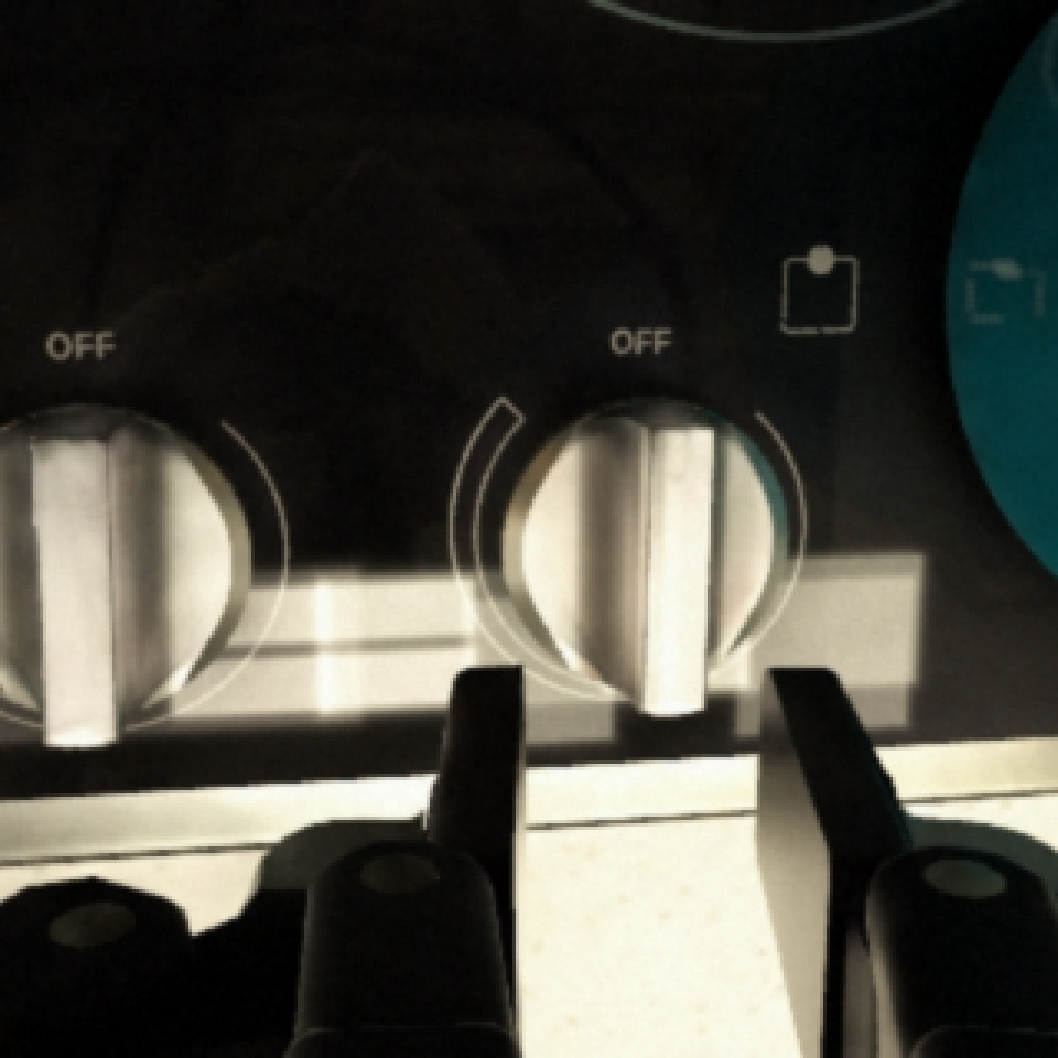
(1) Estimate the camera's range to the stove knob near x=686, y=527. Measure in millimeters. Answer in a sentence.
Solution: The stove knob near x=686, y=527 appears at a camera distance of 195 mm.
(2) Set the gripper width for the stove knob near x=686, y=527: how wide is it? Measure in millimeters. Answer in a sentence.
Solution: The real-world width of the stove knob near x=686, y=527 is close to 41 mm.
